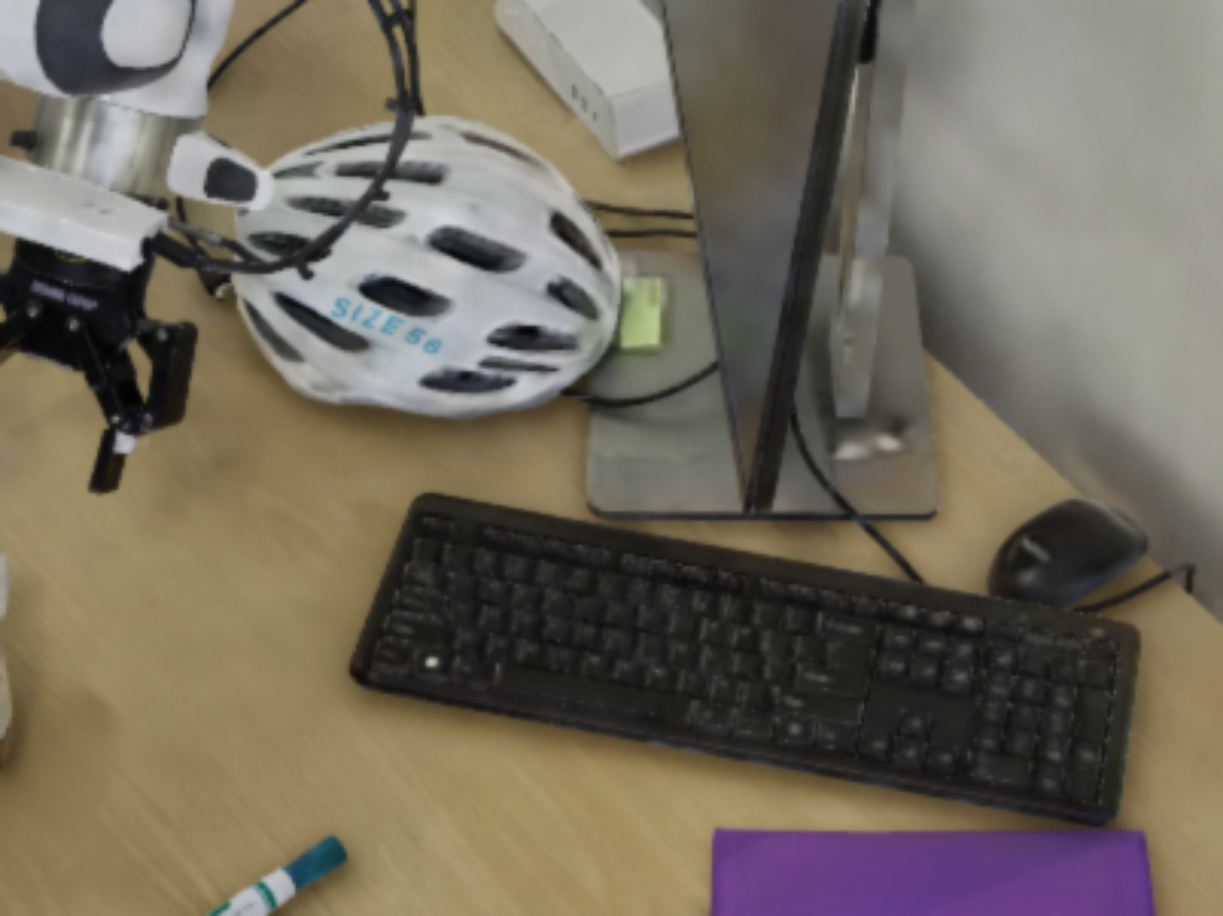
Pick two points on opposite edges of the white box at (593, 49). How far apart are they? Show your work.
True size ≈ 9.6 cm
Endpoints: (551, 86), (650, 1)
Size in the image = √((650 − 551)² + (86 − 1)²) = 130 px
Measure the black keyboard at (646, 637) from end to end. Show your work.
True size ≈ 44.9 cm
Endpoints: (377, 588), (1131, 728)
Size in the image = √((1131 − 377)² + (728 − 588)²) = 767 px
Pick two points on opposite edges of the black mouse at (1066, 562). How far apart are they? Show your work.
True size ≈ 6.0 cm
Endpoints: (1034, 515), (1088, 595)
Size in the image = √((1088 − 1034)² + (595 − 515)²) = 97 px
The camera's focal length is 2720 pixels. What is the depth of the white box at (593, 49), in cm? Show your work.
Distance = focal length × true size ÷ size in the image = 2720 × 9.6 ÷ 130 = 200.9 cm
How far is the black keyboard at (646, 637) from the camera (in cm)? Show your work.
Distance = focal length × true size ÷ size in the image = 2720 × 44.9 ÷ 767 = 159.2 cm
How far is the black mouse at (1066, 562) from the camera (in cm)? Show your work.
Distance = focal length × true size ÷ size in the image = 2720 × 6.0 ÷ 97 = 168.2 cm
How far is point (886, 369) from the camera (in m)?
1.810
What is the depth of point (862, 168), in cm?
163.6
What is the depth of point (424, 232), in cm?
169.4
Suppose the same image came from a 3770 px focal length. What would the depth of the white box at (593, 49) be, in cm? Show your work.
Distance = focal length × true size ÷ size in the image = 3770 × 9.6 ÷ 130 = 278.4 cm
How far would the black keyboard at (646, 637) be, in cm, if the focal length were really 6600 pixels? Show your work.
Distance = focal length × true size ÷ size in the image = 6600 × 44.9 ÷ 767 = 386.4 cm
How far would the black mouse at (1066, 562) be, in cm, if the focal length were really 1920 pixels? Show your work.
Distance = focal length × true size ÷ size in the image = 1920 × 6.0 ÷ 97 = 118.8 cm
